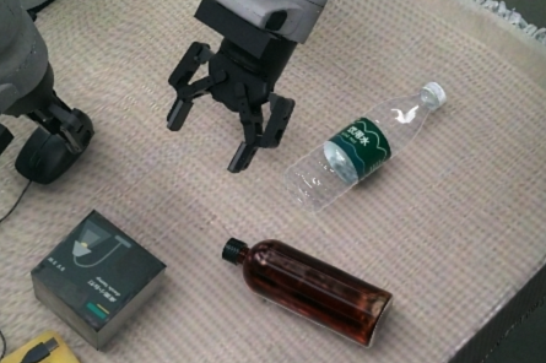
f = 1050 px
> Width of the dark grey box greater than 18cm?
no
> Width of the brown bottle near [271, 266] greater than 4.7cm?
yes
> Width of the clear water bottle near [311, 189] greater than 10cm?
no
